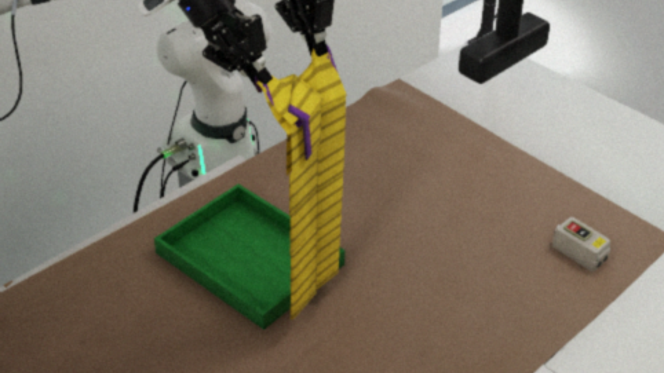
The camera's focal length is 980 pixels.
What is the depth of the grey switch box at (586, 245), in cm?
191.1
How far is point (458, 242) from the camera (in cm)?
196.4
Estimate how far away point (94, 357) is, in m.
1.671
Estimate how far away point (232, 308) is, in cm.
178.1
